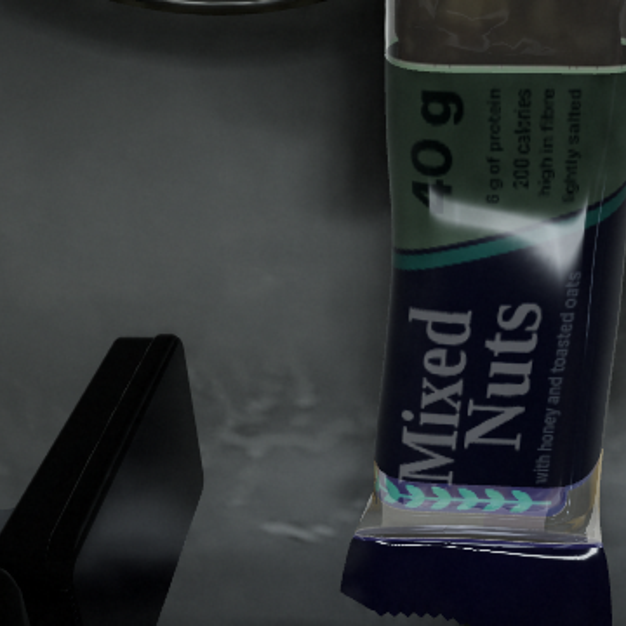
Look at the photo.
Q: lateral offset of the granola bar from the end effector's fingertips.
right by 0.3 centimeters

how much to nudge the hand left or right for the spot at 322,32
left by 1.9 centimeters

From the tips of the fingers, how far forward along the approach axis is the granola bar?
1.8 centimeters

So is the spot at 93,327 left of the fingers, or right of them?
left

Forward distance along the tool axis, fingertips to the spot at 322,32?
3.9 centimeters

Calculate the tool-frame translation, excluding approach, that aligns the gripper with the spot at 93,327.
left by 5.8 centimeters, then down by 1.3 centimeters

